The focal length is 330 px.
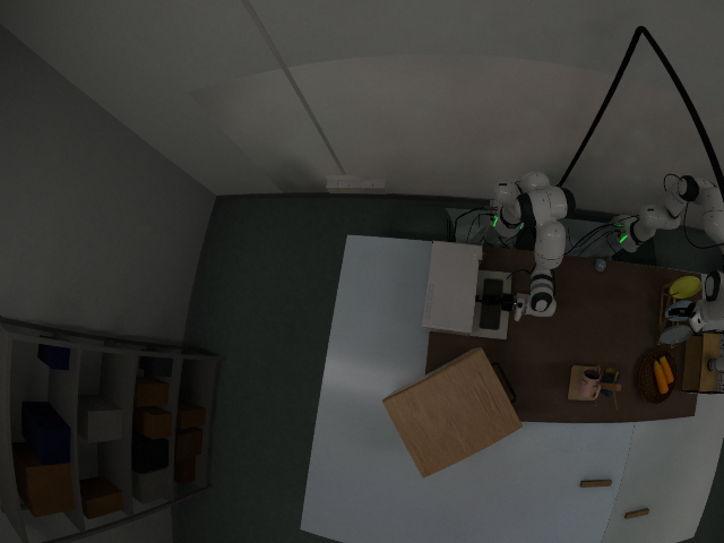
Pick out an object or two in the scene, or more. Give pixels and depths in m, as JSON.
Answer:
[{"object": "wooden plate rack", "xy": [669, 298], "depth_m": 1.103}, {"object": "brown wicker basket", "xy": [656, 398], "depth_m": 1.056}, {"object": "wooden cabinet drawer", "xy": [431, 428], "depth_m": 1.042}, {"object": "white toaster oven", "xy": [444, 298], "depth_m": 1.290}, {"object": "yellow plate", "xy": [689, 282], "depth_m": 0.993}, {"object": "pink mug", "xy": [588, 389], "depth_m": 1.034}]

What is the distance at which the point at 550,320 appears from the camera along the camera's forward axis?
1.323 meters

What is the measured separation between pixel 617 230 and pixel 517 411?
111.8cm

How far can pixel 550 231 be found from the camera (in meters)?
0.917

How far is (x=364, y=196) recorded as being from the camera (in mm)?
2508

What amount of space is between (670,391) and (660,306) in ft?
1.475

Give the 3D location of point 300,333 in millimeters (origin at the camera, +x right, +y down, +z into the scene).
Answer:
(-464, 464, 2389)

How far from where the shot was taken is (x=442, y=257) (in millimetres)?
1333

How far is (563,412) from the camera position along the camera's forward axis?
47.16 inches

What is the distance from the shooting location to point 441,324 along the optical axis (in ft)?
4.153

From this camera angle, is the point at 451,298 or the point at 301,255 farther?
the point at 301,255

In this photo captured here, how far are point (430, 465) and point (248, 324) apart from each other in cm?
192.4

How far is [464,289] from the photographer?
50.36 inches

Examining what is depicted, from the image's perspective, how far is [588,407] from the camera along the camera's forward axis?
3.833 feet

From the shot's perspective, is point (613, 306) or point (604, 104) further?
point (613, 306)

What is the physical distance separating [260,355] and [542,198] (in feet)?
7.290

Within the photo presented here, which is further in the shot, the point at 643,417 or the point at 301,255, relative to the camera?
the point at 301,255

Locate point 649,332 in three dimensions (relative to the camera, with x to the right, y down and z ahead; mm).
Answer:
(1444, 303, 1162)
